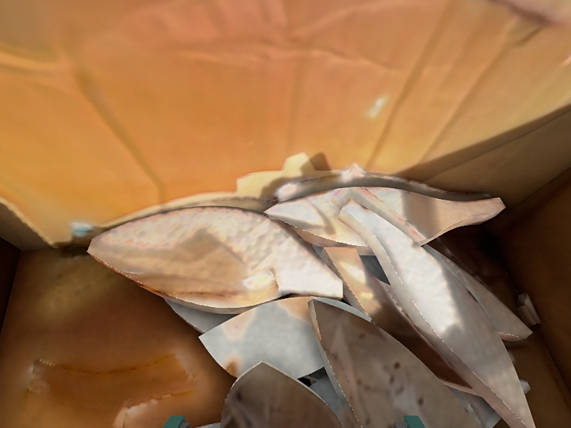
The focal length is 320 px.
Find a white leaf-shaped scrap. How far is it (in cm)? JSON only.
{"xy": [453, 304], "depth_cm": 13.6}
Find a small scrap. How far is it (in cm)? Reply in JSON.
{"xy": [526, 314], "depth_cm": 17.8}
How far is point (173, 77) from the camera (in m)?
0.096
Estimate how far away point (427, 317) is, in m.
0.132
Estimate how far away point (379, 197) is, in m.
0.171
